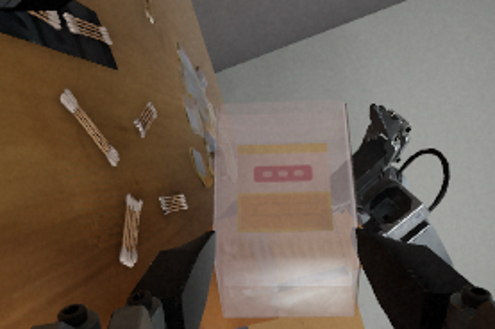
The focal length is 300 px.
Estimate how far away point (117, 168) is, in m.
0.287
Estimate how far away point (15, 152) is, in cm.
18.8
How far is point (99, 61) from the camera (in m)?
0.305
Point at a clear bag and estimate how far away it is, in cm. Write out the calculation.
Pixel: (265, 253)
Edge pixels: (281, 102), (289, 317)
Size in the image = sqrt((289 - 281)^2 + (317 - 102)^2) = 215 px
Real size ≈ 9.3 cm
Depth = focal length * real size / size in the image = 300 * 9.3 / 215 = 13.0 cm
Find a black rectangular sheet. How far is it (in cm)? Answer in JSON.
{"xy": [27, 22], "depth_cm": 22.5}
